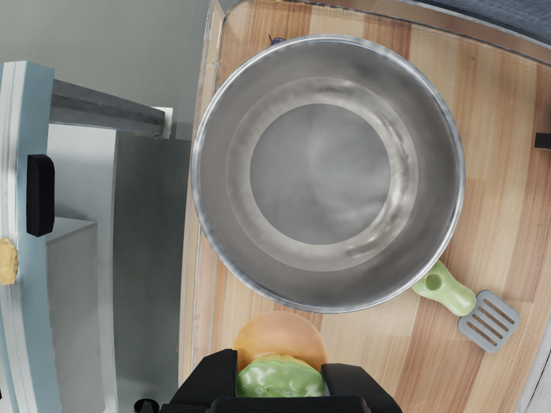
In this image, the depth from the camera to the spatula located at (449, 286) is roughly 214 millimetres.
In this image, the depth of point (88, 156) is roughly 562 millimetres.
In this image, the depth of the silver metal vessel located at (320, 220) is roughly 213 millimetres.
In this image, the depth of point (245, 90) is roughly 176 millimetres.
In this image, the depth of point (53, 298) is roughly 447 millimetres.
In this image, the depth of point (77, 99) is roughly 378 millimetres.
